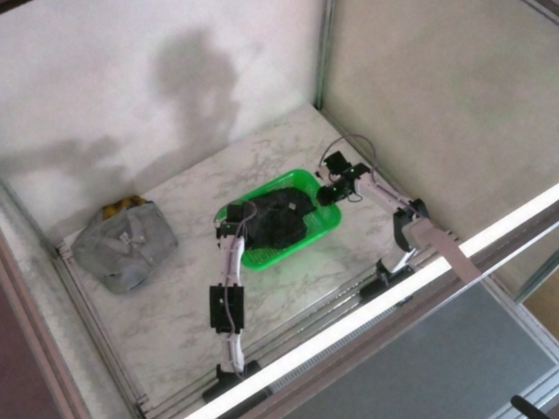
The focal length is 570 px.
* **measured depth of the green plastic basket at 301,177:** 2.03m
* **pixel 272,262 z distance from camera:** 1.84m
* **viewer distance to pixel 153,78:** 1.72m
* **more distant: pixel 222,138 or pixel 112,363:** Pixel 222,138
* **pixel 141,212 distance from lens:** 1.96m
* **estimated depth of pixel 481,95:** 1.62m
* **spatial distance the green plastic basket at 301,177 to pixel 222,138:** 0.37m
